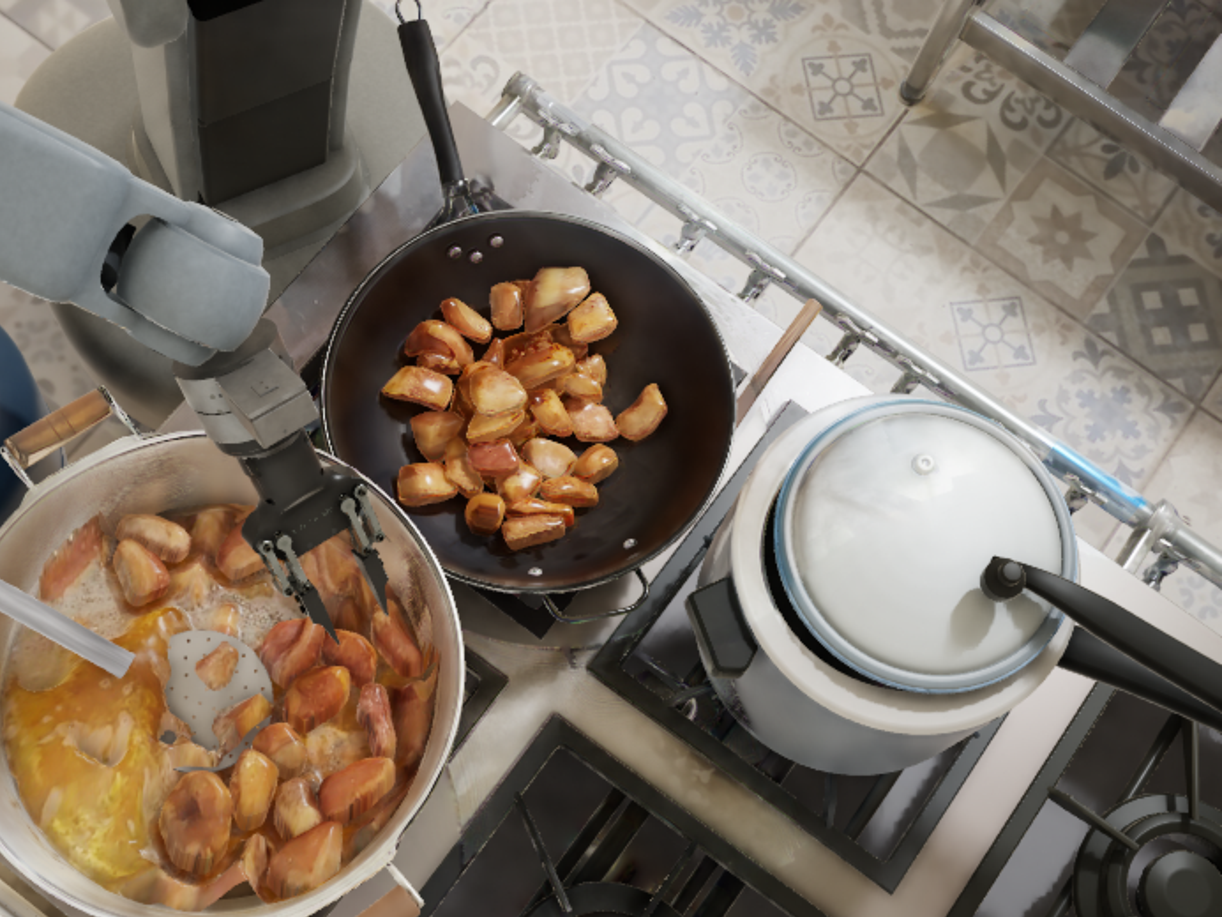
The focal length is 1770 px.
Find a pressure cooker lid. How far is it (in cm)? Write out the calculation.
Pixel: (949, 550)
Opposite edges: (993, 683), (1010, 431)
Size in pixels = √((1010 − 993)² + (683 − 431)²) = 253 px
True size ≈ 19.3 cm
Distance from the camera = focal length × true size / size in pixels = 1770 × 19.3 / 253 = 135.0 cm
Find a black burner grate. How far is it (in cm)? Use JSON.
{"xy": [622, 681], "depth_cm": 146.6}
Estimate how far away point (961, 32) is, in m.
2.47
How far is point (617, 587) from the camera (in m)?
1.50
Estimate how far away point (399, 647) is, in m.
1.38
